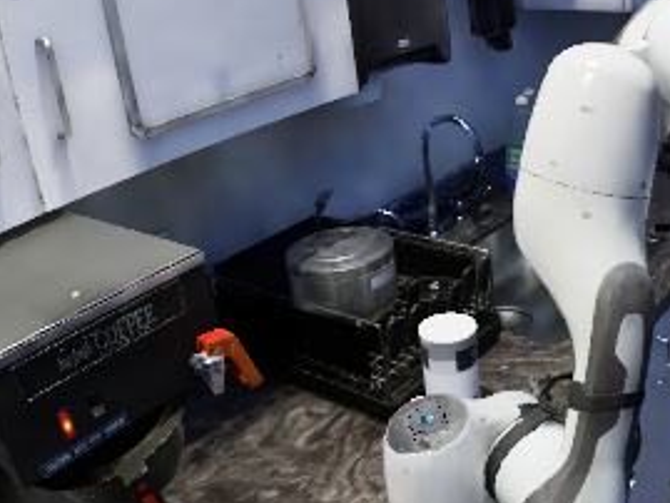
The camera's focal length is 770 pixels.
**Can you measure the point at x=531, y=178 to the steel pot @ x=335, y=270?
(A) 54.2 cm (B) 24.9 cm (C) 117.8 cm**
(A) 54.2 cm

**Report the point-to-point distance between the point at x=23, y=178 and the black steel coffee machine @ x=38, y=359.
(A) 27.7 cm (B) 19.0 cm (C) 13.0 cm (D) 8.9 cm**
(A) 27.7 cm

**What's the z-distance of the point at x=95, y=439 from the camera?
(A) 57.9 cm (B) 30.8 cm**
(A) 57.9 cm

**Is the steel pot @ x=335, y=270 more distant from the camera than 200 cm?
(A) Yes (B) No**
(B) No

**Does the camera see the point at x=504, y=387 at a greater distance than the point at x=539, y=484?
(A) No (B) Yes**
(B) Yes

